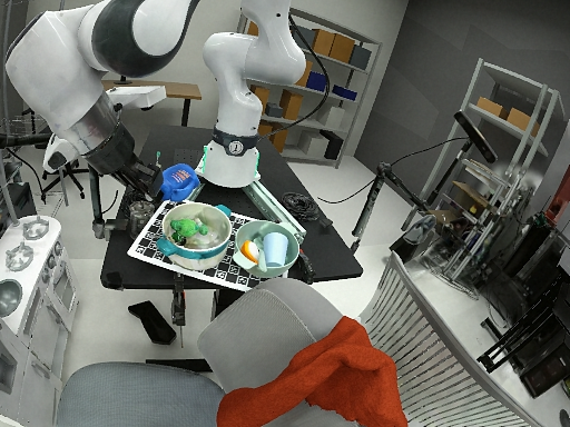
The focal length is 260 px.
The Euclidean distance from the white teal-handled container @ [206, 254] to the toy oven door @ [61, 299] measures 37.7 inches.
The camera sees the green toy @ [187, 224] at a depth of 18.3 inches.
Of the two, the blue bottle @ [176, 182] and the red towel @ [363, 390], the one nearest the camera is the red towel.
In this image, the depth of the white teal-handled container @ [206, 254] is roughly 16.1 inches.
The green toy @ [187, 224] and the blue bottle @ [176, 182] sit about 3.2 inches from each other.
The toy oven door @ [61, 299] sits 31.0 inches from the camera.
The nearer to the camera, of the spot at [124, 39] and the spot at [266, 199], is the spot at [124, 39].
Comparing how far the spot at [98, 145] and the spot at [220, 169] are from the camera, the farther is the spot at [220, 169].
